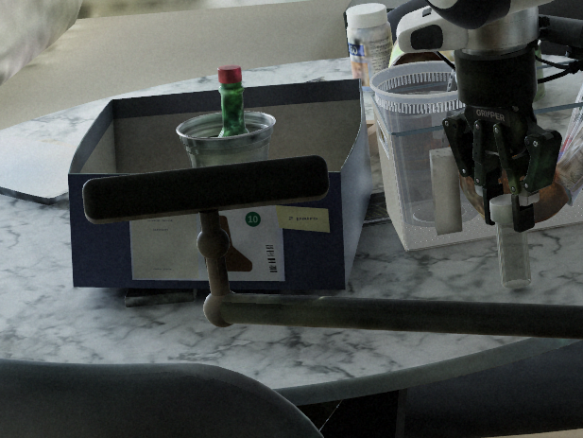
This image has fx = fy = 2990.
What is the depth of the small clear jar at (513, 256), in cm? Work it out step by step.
Physical size ≈ 6.4 cm
Edges: (510, 223), (516, 288)
Apparent size = √((516 − 510)² + (288 − 223)²) = 65 px
Distance from the camera = focal length × physical size / apparent size = 2990 × 6.4 / 65 = 294.4 cm
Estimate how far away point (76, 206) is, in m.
2.883
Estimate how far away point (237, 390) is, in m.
2.575
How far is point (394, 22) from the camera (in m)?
3.655
